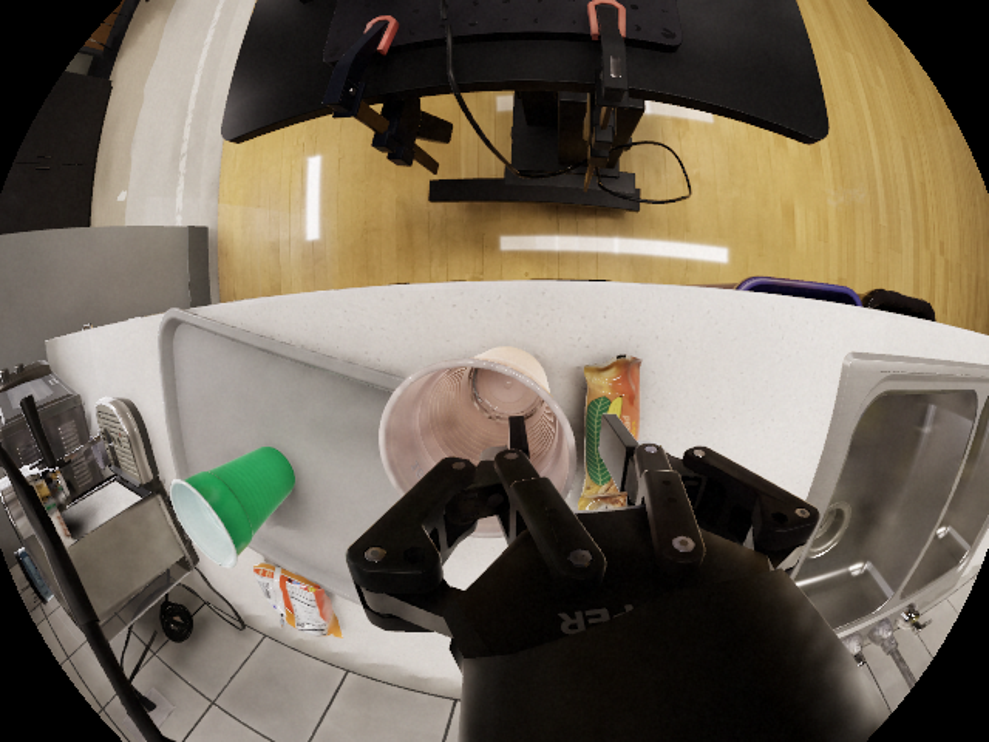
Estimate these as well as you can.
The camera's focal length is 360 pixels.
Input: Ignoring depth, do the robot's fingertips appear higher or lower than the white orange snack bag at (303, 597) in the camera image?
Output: Higher
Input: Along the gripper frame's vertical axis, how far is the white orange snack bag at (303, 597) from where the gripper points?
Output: Down 11.3 inches
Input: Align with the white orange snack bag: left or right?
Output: Left
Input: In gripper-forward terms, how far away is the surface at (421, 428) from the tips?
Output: 0.9 inches
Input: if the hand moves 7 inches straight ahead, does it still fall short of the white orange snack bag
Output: No
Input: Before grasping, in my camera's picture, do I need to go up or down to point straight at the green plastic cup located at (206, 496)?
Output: Down
